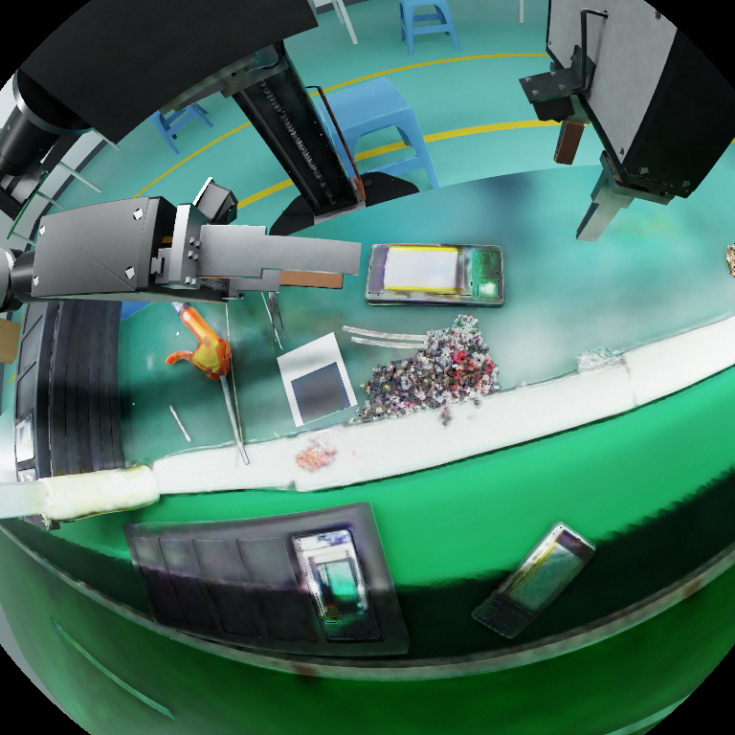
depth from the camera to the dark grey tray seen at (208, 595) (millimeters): 374
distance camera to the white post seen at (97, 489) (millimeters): 318
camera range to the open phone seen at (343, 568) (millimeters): 335
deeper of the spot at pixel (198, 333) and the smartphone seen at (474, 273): spot at pixel (198, 333)
